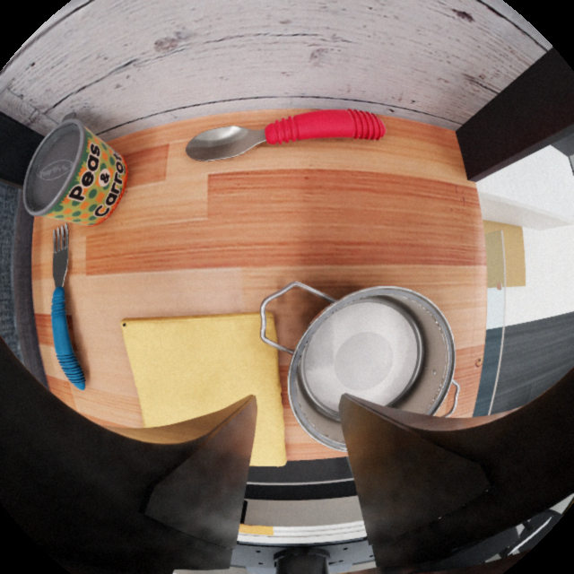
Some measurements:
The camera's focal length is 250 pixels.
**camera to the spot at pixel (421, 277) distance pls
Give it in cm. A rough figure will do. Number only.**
15

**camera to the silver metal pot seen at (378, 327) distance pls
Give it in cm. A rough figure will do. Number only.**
15

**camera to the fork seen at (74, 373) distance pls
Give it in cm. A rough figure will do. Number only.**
14

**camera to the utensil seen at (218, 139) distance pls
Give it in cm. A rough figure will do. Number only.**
15

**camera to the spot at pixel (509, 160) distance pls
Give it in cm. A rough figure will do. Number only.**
10

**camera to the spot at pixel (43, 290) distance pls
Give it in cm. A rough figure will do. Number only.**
15

